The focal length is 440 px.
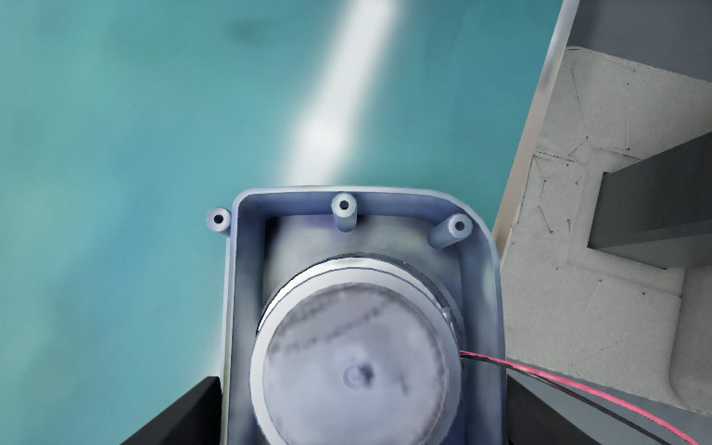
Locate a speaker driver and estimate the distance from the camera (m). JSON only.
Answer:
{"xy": [346, 373], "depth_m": 0.091}

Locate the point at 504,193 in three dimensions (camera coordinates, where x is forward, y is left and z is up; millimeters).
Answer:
(151, -50, 10)

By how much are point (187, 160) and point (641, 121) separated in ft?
2.454

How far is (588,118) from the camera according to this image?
2.265ft

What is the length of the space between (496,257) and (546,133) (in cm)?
66.4

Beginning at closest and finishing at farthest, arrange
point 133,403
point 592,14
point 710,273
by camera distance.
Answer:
point 133,403
point 710,273
point 592,14

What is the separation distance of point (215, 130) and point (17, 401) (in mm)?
107

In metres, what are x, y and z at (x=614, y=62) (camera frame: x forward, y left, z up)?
(0.704, -0.409, 0.253)

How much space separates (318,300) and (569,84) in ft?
2.409

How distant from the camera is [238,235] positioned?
9.8cm

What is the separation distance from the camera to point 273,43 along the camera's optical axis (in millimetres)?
157

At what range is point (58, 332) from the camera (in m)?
0.143

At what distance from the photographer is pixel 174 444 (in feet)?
0.271

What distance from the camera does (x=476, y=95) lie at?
0.511 ft

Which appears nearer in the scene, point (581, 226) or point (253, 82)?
point (253, 82)

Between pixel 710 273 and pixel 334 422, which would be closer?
pixel 334 422

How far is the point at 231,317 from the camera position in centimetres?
9.5

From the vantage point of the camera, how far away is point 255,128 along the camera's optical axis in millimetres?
153
